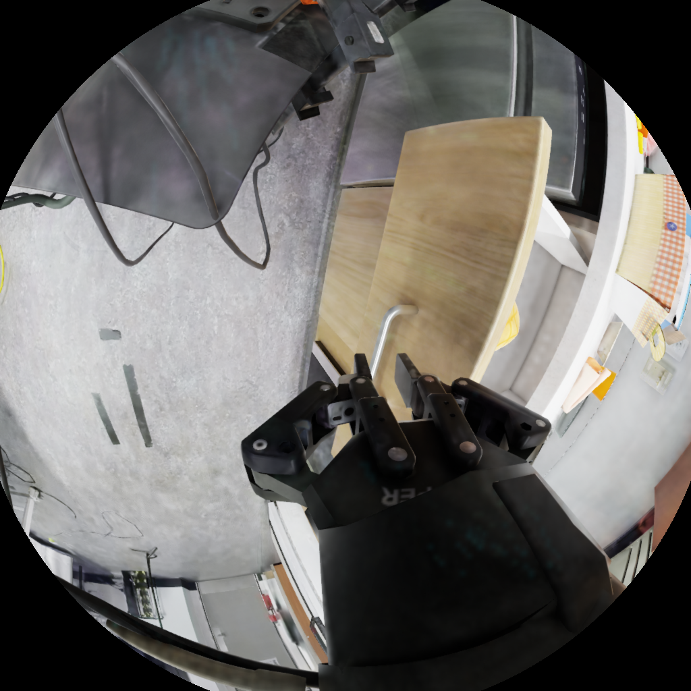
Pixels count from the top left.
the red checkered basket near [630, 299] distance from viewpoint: 20.1 cm.
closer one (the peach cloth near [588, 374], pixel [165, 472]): The peach cloth near [588, 374].
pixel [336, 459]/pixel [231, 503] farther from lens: Pixel [231, 503].
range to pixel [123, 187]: 8.7 cm.
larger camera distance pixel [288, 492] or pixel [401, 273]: Pixel [401, 273].
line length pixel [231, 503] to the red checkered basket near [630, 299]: 212.6 cm.
